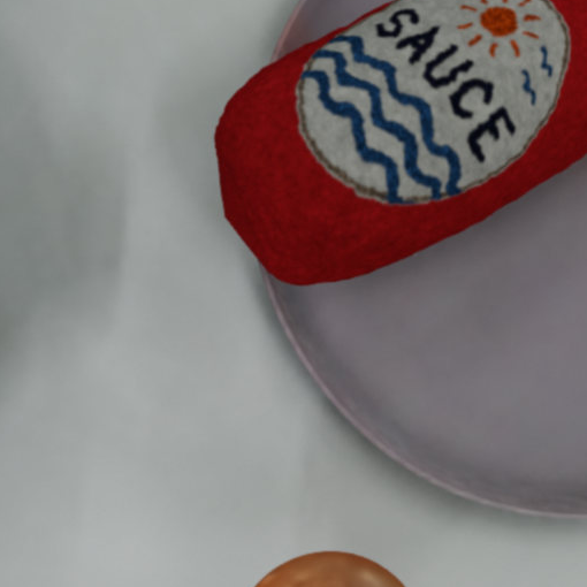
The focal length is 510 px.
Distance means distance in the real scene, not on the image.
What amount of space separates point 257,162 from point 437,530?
0.169 m

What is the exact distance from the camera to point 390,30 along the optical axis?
0.490ft

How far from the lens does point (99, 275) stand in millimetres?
225

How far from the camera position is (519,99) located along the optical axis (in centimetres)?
14.3

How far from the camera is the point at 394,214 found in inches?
5.80

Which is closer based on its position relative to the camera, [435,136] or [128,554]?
[435,136]

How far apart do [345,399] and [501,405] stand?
0.068 metres

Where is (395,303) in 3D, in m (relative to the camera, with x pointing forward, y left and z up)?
(0.212, -0.043, -0.004)

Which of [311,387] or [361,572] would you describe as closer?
[361,572]

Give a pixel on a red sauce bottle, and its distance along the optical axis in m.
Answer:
[355,119], 0.140 m

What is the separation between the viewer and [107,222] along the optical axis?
227 millimetres

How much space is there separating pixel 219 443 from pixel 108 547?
2.58 inches

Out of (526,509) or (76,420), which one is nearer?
(526,509)

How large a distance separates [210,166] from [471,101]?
0.119 metres

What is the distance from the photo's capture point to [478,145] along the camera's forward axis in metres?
0.143

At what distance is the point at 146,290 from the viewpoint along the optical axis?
22.4 cm

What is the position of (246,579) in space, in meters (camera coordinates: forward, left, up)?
(0.211, 0.020, -0.125)

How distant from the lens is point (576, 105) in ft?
0.504
